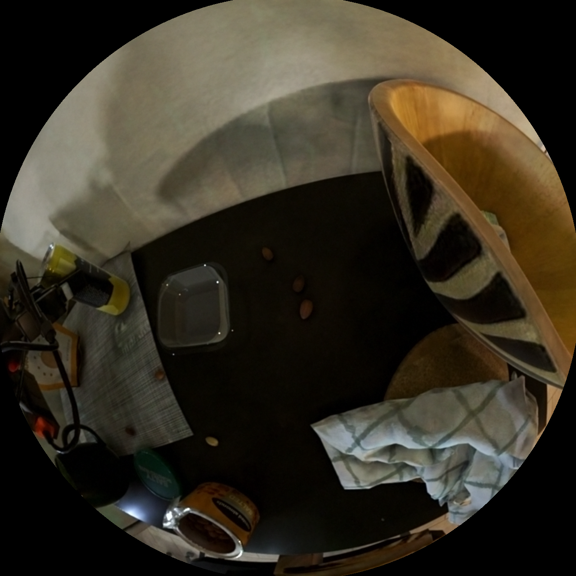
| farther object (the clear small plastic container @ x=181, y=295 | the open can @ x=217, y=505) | the clear small plastic container |
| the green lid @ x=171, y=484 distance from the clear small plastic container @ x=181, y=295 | 0.26 m |
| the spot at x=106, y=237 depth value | 0.23 m |
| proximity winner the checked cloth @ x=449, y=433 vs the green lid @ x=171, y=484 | the checked cloth |
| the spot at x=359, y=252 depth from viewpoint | 0.21 m |
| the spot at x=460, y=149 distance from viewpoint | 0.14 m |
